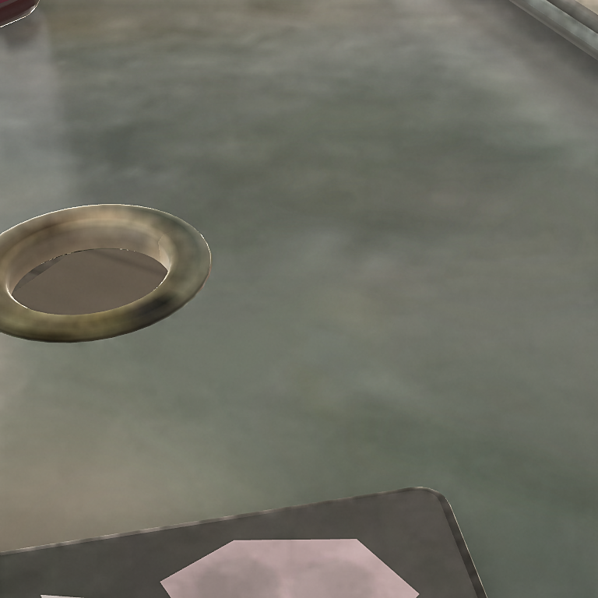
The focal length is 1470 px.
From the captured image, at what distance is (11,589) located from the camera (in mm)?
305

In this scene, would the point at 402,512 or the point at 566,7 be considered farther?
the point at 566,7

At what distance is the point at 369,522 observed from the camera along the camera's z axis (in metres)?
0.316

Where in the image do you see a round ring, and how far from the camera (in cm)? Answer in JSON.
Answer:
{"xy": [103, 220], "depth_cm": 47.7}

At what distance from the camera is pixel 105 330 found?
425 mm

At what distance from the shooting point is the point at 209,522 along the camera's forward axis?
319 mm

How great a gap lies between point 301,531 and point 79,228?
19.1 cm

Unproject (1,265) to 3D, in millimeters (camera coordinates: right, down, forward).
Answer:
(-93, -11, 457)

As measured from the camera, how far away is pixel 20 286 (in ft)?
5.968

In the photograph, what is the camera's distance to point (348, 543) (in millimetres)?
311

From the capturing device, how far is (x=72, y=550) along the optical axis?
0.314 m

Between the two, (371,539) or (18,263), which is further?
(18,263)

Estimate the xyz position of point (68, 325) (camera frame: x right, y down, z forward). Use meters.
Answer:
(-0.067, 0.008, 0.428)

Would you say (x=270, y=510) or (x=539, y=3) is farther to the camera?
(x=539, y=3)

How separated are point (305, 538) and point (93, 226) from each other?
0.192 m

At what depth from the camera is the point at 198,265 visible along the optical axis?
0.451m

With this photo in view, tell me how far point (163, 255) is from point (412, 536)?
181 mm

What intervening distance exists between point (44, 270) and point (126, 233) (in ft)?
4.578
